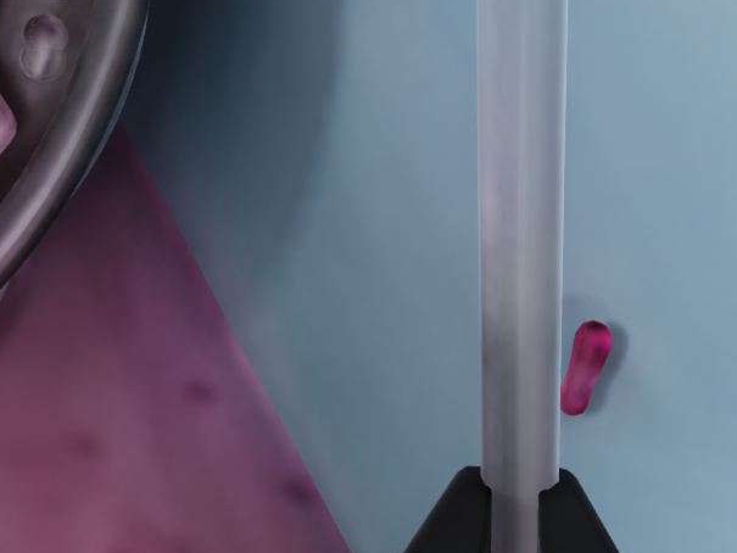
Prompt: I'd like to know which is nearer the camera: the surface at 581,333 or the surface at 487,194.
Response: the surface at 487,194

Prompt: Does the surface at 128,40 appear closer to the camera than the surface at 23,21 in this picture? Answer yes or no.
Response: yes

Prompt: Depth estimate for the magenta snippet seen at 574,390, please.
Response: 16.6 centimetres

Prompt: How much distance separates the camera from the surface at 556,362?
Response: 9.7 centimetres

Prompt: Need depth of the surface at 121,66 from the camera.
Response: 16.3 centimetres

